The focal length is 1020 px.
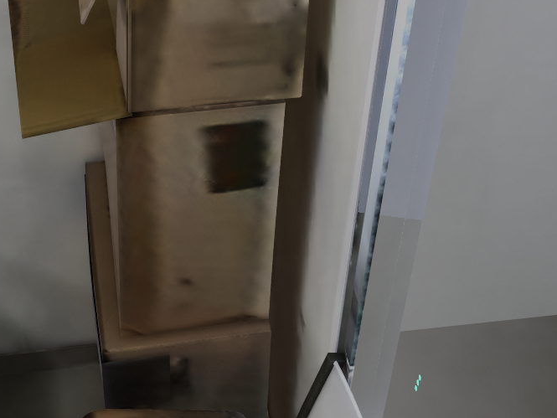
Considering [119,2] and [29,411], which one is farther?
[29,411]

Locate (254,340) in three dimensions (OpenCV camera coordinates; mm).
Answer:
(-48, 257, 2014)

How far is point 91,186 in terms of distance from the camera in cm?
227.0

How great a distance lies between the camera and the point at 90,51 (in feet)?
5.614

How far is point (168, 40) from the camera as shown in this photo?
5.007ft

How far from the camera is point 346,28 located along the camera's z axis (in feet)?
4.975

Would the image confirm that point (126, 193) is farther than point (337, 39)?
Yes

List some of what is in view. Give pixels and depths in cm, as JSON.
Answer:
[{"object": "tall carton", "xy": [219, 259], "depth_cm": 187.7}]

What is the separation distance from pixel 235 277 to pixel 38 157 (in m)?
0.656

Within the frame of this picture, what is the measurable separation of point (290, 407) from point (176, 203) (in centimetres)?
74.6

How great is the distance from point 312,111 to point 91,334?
1.225 meters

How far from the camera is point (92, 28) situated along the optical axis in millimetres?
1757

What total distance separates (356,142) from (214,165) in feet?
0.966

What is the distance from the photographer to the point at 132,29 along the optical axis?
150.1 cm

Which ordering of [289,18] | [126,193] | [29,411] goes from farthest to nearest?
1. [29,411]
2. [126,193]
3. [289,18]

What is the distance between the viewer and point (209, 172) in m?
1.720

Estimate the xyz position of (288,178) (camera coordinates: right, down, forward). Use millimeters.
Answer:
(20, -63, 2085)

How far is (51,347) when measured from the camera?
277.0cm
